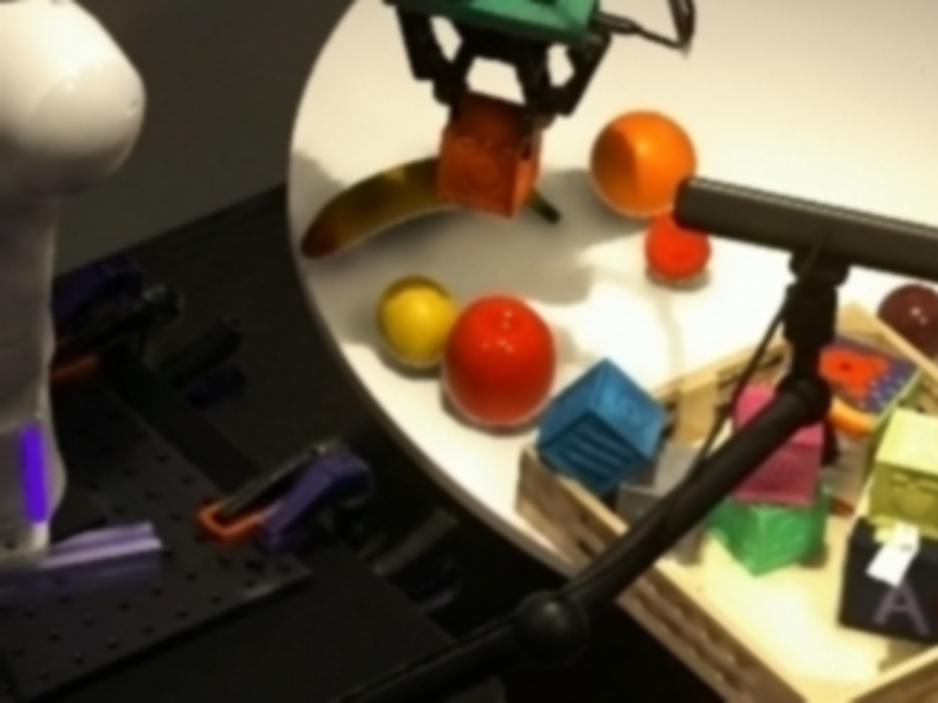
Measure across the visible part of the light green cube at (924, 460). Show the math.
Real span ≈ 7.0 cm
Endpoints: (910, 524), (935, 416)
Span in pixels = √((935 - 910)² + (524 - 416)²) = 111 px
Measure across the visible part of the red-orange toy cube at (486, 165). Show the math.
Real span ≈ 7.5 cm
Endpoints: (476, 209), (504, 97)
Span in pixels = √((504 - 476)² + (209 - 97)²) = 115 px
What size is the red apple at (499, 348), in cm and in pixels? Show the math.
Real span ≈ 8.4 cm
Endpoints: (499, 295), (499, 424)
Span in pixels = 424 - 295 = 129 px
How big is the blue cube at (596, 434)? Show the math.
Real span ≈ 7.4 cm
Endpoints: (562, 472), (639, 387)
Span in pixels = √((639 - 562)² + (472 - 387)²) = 115 px
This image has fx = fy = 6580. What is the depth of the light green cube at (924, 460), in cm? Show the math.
Distance from the camera = focal length × real span / span in pixels = 6580 × 7.0 / 111 = 415.0 cm
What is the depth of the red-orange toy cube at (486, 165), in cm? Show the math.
Distance from the camera = focal length × real span / span in pixels = 6580 × 7.5 / 115 = 429.1 cm
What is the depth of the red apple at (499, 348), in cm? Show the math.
Distance from the camera = focal length × real span / span in pixels = 6580 × 8.4 / 129 = 428.5 cm
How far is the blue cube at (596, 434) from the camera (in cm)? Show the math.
Distance from the camera = focal length × real span / span in pixels = 6580 × 7.4 / 115 = 423.4 cm
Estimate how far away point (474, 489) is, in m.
4.227
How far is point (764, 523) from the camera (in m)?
4.158
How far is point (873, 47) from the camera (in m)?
4.665
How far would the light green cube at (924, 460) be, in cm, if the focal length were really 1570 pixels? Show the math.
Distance from the camera = focal length × real span / span in pixels = 1570 × 7.0 / 111 = 99.0 cm
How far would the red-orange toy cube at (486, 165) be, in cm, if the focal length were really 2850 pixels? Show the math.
Distance from the camera = focal length × real span / span in pixels = 2850 × 7.5 / 115 = 185.9 cm
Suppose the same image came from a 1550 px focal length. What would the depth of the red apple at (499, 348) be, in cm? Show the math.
Distance from the camera = focal length × real span / span in pixels = 1550 × 8.4 / 129 = 100.9 cm
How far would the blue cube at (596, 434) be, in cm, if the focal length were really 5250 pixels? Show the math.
Distance from the camera = focal length × real span / span in pixels = 5250 × 7.4 / 115 = 337.8 cm
